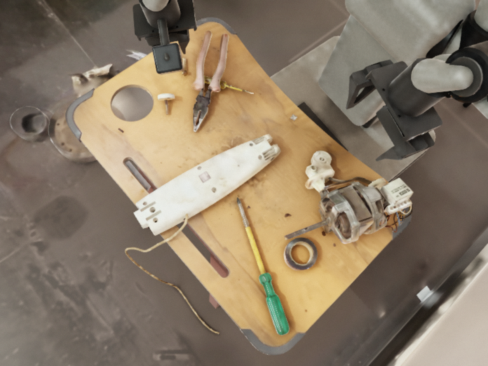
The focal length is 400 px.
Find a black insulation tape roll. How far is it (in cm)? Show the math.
Position in the image: (311, 261)
Opposite edges: (288, 266), (312, 242)
Apparent size = sqrt((312 - 288)**2 + (266 - 242)**2) = 34 px
Actual size ~ 6.0 cm
Distance = focal length * actual size / apparent size = 400 * 6.0 / 34 = 70.6 cm
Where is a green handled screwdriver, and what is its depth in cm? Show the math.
Position in the image: (274, 308)
Opposite edges: (264, 273), (284, 334)
Apparent size = sqrt((284 - 264)**2 + (334 - 273)**2) = 64 px
Actual size ~ 10.3 cm
Distance = focal length * actual size / apparent size = 400 * 10.3 / 64 = 64.4 cm
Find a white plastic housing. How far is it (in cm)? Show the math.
Position in the image: (197, 185)
Opposite edges: (139, 223), (269, 145)
Apparent size = sqrt((269 - 139)**2 + (223 - 145)**2) = 152 px
Actual size ~ 26.5 cm
Distance = focal length * actual size / apparent size = 400 * 26.5 / 152 = 69.7 cm
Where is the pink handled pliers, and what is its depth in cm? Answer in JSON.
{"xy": [198, 107], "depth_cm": 77.8}
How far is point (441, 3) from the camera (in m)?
0.655
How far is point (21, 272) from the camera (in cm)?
114.3
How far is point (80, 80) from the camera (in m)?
1.361
